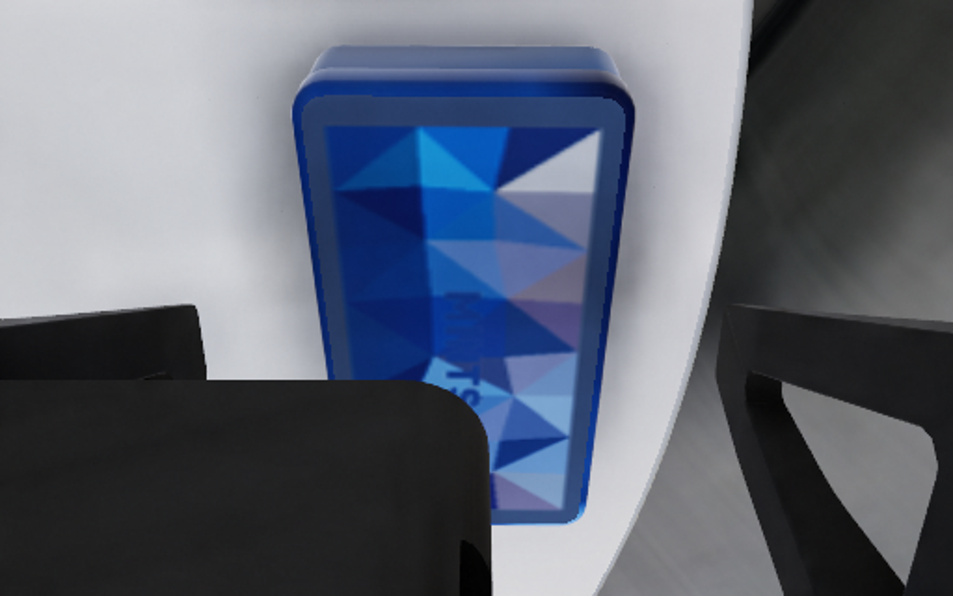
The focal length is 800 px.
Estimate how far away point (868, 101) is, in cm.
47.7
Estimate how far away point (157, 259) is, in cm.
14.7
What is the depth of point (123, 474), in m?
0.05
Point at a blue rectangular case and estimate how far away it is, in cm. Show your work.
Location: (468, 237)
Edges: (312, 280), (613, 287)
Apparent size = sqrt((613 - 312)**2 + (287 - 280)**2) = 301 px
Real size ~ 4.7 cm
Depth = focal length * real size / apparent size = 800 * 4.7 / 301 = 12.5 cm
